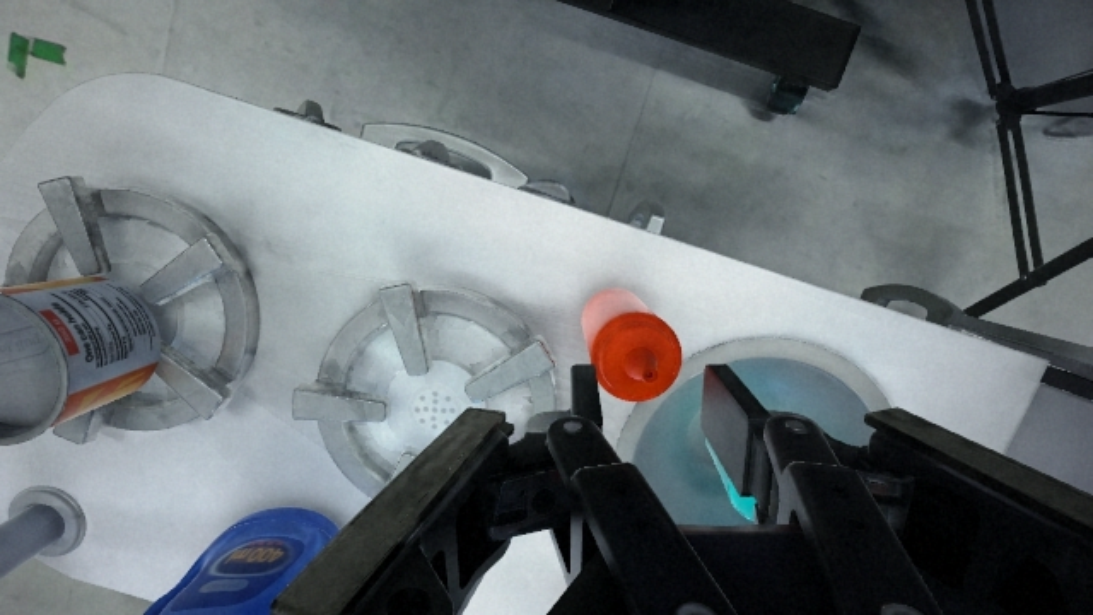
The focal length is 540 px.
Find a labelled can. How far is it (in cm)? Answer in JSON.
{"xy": [108, 351], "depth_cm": 24.2}
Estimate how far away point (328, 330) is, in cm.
29.8
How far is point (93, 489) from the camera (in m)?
0.317
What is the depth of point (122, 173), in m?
0.285
